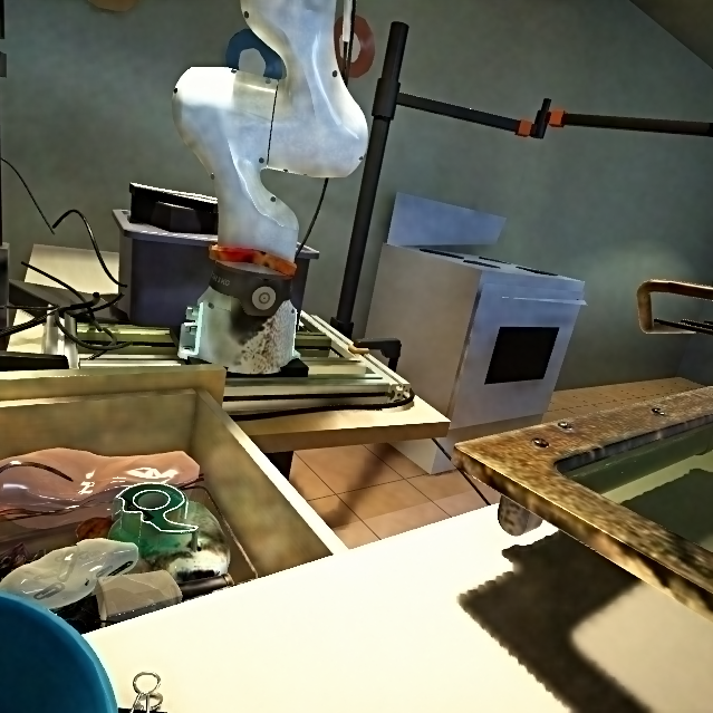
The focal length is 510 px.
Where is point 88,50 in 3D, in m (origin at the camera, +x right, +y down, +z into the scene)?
(-0.829, -0.946, 1.568)

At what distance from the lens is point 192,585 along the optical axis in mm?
404

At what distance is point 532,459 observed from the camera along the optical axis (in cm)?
22.1

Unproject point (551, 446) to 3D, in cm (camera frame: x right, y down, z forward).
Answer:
(9.2, 4.3, 23.8)

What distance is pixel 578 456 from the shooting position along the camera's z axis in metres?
0.233

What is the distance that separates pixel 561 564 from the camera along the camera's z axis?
0.854ft

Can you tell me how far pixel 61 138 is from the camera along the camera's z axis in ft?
5.263

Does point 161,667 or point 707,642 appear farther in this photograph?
point 707,642

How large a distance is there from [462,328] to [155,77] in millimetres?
1423

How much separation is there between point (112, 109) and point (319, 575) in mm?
1866

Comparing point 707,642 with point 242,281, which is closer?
point 707,642

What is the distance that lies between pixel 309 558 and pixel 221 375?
267mm

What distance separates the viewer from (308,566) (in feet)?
0.737

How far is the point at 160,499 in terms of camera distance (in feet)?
1.555

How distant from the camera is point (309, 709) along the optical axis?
162 millimetres

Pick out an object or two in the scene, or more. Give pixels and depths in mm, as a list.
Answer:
- tape dispenser (156, 531): 424 mm

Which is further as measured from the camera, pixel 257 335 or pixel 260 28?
pixel 257 335

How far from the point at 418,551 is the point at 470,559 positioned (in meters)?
0.026
